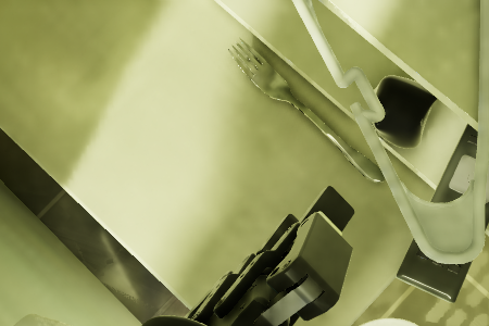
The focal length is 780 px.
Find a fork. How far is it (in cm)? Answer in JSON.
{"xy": [267, 85], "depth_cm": 71.2}
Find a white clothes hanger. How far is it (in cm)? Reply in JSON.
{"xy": [460, 236], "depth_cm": 47.6}
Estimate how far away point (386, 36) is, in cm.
50.7
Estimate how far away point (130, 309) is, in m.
1.506
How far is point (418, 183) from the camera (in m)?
0.685
